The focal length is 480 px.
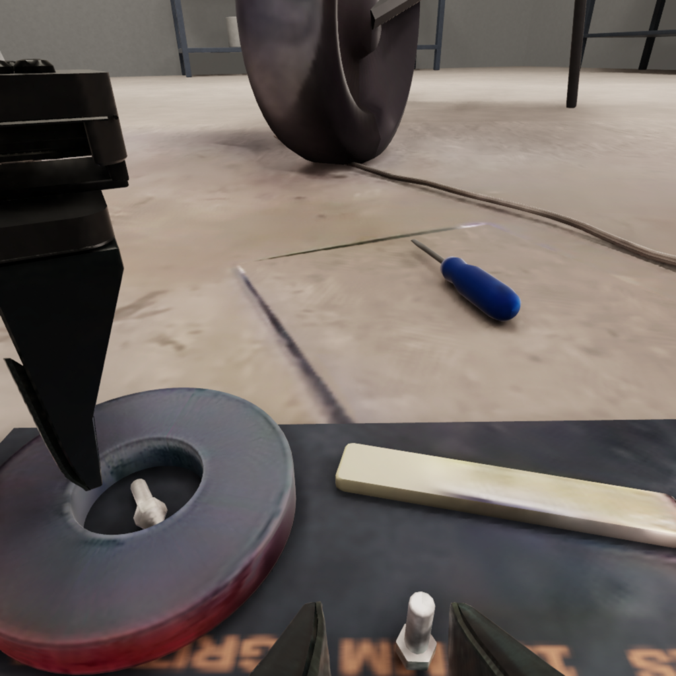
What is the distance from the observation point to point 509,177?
0.59 m

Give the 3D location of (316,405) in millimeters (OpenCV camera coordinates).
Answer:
(-10, 30, 211)

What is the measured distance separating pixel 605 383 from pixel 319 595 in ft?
0.54

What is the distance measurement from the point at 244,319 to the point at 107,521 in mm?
147

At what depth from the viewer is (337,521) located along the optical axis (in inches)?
6.00

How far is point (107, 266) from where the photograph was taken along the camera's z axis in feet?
0.28

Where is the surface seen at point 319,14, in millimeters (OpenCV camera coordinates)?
(-18, -313, 461)

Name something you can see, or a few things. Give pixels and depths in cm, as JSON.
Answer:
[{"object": "pale yellow bar", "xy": [564, 510], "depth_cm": 14.7}, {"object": "silver bolt", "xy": [418, 653], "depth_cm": 11.3}]

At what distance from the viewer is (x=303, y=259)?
0.36 meters

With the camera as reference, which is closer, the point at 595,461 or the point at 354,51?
the point at 595,461

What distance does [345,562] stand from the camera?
0.14 meters

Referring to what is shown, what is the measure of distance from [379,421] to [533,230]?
0.29 meters

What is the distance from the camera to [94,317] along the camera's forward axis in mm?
90

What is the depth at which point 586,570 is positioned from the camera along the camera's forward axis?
13.7cm

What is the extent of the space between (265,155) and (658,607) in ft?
2.40

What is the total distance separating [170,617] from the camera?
113 millimetres

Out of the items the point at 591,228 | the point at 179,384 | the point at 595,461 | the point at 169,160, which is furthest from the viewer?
the point at 169,160

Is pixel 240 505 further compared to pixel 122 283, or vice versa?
pixel 122 283
